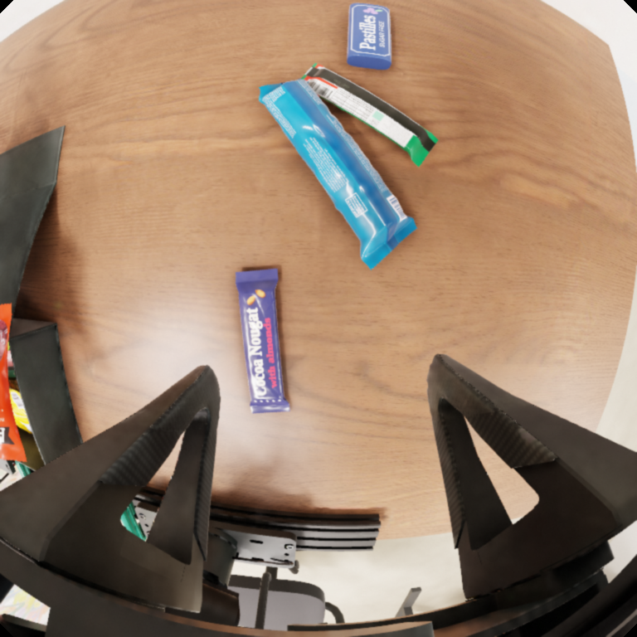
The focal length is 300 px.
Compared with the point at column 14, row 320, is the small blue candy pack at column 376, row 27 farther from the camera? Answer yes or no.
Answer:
No
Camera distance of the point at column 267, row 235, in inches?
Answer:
10.0 in
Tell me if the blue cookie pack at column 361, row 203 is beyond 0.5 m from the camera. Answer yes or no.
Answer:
No
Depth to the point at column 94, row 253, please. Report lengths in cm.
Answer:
25.2 cm
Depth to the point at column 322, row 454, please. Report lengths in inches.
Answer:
11.8 in
